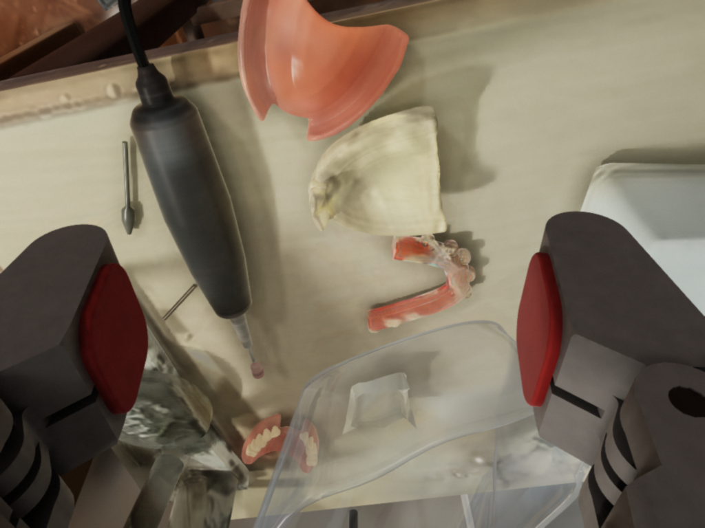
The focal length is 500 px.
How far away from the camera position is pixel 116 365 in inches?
4.48

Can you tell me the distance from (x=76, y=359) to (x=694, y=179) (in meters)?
0.245

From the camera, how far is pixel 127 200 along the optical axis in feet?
0.763

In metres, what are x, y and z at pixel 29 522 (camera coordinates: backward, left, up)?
(-0.097, 0.063, -0.050)

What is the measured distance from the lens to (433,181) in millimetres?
212

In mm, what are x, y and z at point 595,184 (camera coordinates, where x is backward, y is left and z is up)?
(-228, -111, 36)

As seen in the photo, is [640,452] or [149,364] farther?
[149,364]

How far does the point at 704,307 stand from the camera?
196 mm

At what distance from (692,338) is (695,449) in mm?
26

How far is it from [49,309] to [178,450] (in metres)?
0.268

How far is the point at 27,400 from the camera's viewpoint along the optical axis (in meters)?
0.097

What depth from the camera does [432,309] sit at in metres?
0.271

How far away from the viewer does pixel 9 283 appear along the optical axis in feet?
0.364

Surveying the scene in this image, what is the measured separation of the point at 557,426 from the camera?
0.109 meters

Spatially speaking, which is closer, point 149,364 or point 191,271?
point 191,271

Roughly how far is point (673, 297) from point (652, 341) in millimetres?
15

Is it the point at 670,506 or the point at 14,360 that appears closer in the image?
the point at 670,506
